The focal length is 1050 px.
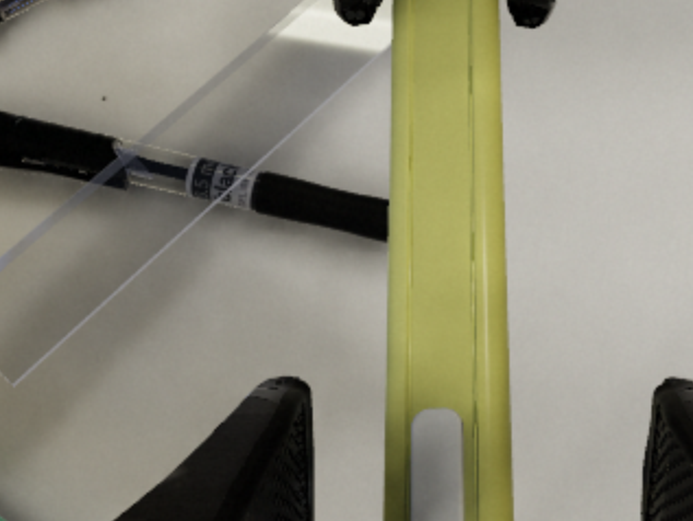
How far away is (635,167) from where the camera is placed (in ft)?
0.942

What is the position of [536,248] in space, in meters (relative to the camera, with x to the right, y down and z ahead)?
(0.052, -0.003, 0.283)

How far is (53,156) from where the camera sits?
0.961ft

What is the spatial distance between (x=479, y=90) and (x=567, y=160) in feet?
0.531

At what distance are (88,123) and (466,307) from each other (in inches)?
8.04

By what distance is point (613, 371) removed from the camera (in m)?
0.272

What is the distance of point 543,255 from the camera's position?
0.926ft

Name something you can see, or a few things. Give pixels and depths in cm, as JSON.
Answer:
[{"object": "clear ruler", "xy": [219, 141], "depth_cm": 28.7}]

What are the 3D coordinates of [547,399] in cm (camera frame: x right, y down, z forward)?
(5.3, 3.6, 27.1)

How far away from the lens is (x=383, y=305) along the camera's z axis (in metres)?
0.282

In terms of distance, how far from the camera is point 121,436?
0.279 m

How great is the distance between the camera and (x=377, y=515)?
0.876ft

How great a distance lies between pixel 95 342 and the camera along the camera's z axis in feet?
0.941

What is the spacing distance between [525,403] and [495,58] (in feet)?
0.498
